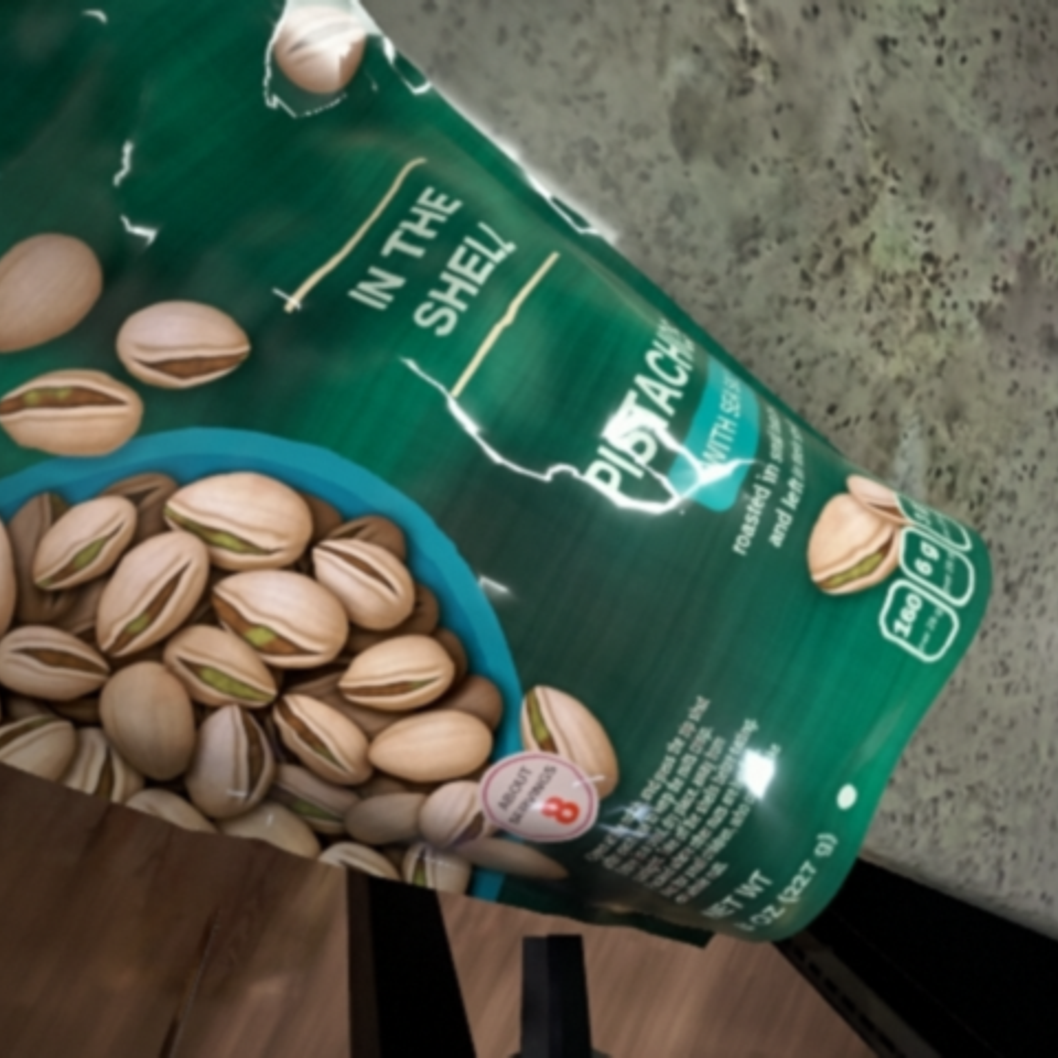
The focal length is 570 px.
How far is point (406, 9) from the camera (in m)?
0.113
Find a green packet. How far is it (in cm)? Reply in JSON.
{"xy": [256, 426], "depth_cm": 8.6}
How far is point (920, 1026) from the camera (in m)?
0.269
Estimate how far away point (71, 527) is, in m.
0.083
